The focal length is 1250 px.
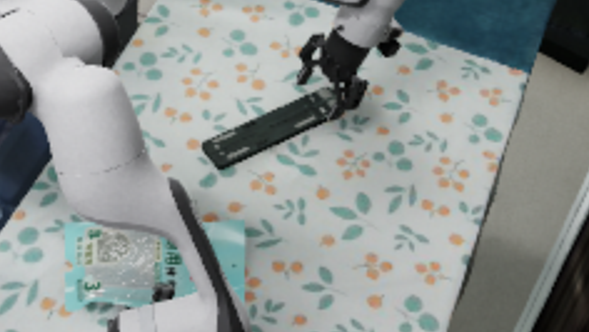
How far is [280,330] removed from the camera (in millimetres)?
1920

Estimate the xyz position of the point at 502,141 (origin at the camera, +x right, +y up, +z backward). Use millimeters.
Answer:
(372, 44, -2225)

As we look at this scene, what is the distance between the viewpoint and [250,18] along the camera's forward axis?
234.5cm

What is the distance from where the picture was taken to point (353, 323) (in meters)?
1.944

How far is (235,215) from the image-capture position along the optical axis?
2.048 metres

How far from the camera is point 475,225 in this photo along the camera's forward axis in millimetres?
2095

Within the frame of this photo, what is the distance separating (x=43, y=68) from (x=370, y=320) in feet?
2.396

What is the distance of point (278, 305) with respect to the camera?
194.8cm

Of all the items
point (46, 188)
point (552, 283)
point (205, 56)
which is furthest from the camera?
point (552, 283)

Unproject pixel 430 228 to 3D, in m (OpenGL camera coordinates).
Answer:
(0.226, -0.103, -2.080)

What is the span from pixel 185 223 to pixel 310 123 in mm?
694

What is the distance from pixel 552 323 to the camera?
2.584 meters

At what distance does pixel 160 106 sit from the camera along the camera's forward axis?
2.179 metres

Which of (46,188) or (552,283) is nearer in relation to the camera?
(46,188)

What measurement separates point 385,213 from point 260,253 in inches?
9.03

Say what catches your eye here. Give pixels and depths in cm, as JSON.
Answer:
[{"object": "black case", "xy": [572, 18], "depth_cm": 346.8}, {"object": "black folded stand", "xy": [310, 113], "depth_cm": 219.3}]

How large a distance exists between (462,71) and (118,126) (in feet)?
3.353

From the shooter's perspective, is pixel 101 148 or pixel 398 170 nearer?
pixel 101 148
